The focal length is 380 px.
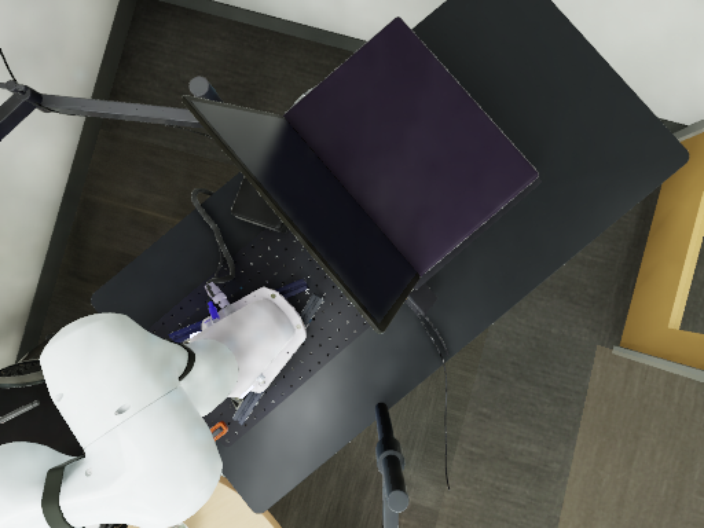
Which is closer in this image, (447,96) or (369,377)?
(447,96)

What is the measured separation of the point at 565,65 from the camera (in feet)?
2.679

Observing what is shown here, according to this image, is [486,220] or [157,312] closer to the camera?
[486,220]

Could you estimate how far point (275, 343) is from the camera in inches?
27.41

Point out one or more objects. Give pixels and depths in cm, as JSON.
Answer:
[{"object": "computer", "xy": [406, 168], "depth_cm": 64.9}]

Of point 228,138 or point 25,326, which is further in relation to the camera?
point 25,326

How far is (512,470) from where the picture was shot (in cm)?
169.6

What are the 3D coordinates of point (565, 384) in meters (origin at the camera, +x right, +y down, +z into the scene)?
(0.961, 0.541, 1.700)

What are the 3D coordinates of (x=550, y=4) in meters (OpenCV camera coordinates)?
(0.432, -0.564, 0.823)

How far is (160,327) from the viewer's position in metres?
0.813

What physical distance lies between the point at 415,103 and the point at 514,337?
1.370m

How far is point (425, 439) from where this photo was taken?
170.4 cm

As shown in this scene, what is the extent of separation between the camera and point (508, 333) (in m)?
1.709

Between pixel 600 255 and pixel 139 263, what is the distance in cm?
181.6

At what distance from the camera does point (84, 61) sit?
1578mm

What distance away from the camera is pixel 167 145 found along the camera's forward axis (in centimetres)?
174.9

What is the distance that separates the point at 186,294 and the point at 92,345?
436mm

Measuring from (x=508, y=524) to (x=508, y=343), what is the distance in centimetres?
80.8
